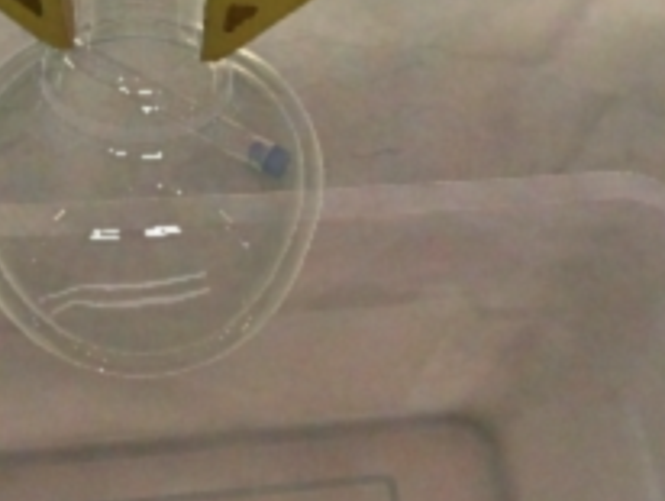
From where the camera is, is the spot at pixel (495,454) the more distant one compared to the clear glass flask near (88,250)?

Yes

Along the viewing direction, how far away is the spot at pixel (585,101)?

22.7 in

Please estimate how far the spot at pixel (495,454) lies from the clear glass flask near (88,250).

12.6 in

